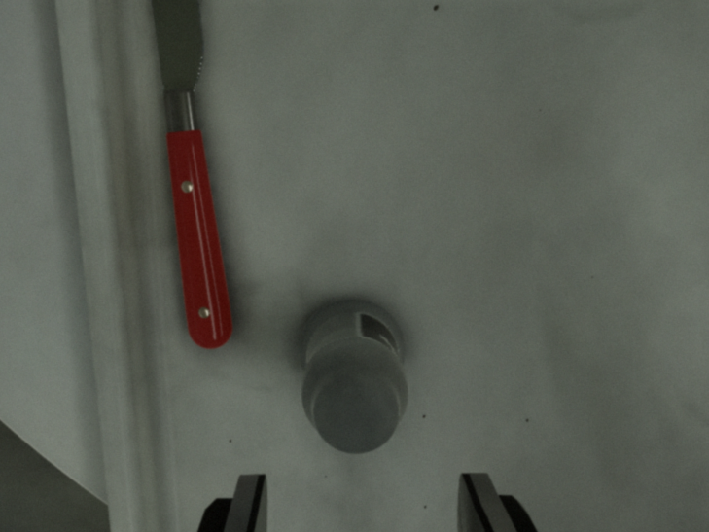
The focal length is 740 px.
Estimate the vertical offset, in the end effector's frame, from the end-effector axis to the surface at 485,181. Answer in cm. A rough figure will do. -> up by 7 centimetres
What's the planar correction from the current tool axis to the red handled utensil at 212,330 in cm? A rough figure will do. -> left by 6 centimetres, up by 1 centimetre
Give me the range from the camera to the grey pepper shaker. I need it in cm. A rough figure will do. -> approx. 24 centimetres
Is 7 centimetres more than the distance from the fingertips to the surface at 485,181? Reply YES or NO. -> NO
